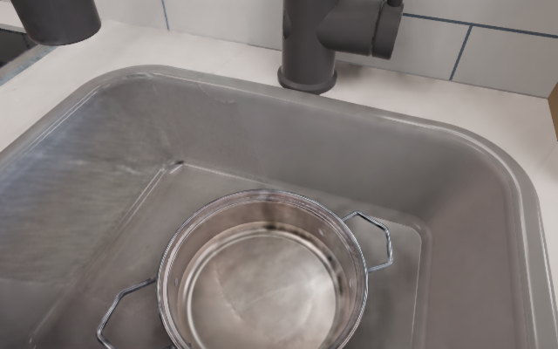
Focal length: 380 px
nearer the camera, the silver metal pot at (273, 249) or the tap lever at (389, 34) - The tap lever
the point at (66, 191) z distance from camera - 205 mm
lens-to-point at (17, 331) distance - 183 mm
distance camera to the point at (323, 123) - 215 mm
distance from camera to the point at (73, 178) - 208 mm
